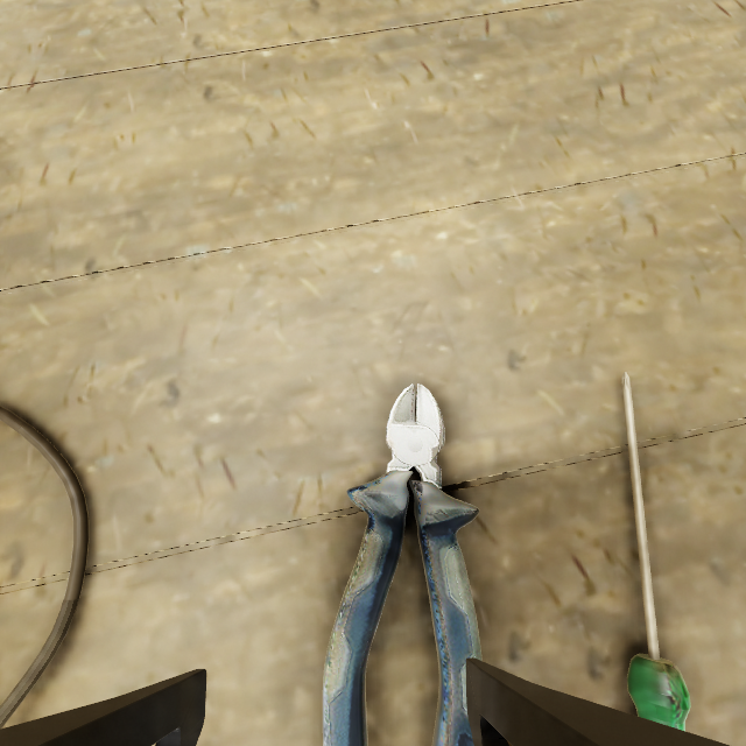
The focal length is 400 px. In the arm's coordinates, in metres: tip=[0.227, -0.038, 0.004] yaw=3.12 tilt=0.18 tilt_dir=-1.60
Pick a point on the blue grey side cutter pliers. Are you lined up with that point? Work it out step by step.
Blue grey side cutter pliers: pixel (342, 725)
Going straight down, the gripper lands at: (346, 634)
Offset right in the picture ≈ -0.001 m
Offset up in the picture ≈ -0.029 m
Picture right, in the arm's axes = (cos(yaw), sin(yaw)) = (cos(3.12), sin(3.12)) = (-1.000, 0.022)
Picture up, in the arm's axes = (-sin(yaw), cos(yaw)) = (-0.022, -1.000)
Move = offset right * picture right + offset up * picture up = -0.001 * (-1.000, 0.022) + (-0.029) * (-0.022, -1.000) = (0.002, 0.029) m
Target = tip + move = (0.227, -0.038) + (0.002, 0.029) = (0.229, -0.009) m
Length of the move = sqrt(0.002^2 + 0.029^2) = 0.029 m
Lined up (within 0.02 m)? 0.029 >= 0.02, so no
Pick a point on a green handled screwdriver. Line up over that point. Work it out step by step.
Green handled screwdriver: pixel (653, 681)
Going straight down, the gripper lands at: (346, 634)
Offset right in the picture ≈ 0.116 m
Offset up in the picture ≈ -0.016 m
Picture right, in the arm's axes = (cos(yaw), sin(yaw)) = (cos(3.12), sin(3.12)) = (-1.000, 0.022)
Picture up, in the arm's axes = (-sin(yaw), cos(yaw)) = (-0.022, -1.000)
Move = offset right * picture right + offset up * picture up = 0.116 * (-1.000, 0.022) + (-0.016) * (-0.022, -1.000) = (-0.116, 0.019) m
Target = tip + move = (0.227, -0.038) + (-0.116, 0.019) = (0.111, -0.019) m
Length of the move = sqrt((-0.116)^2 + 0.019^2) = 0.118 m
Lined up to begin with (within 0.02 m)? 0.118 >= 0.02, so no
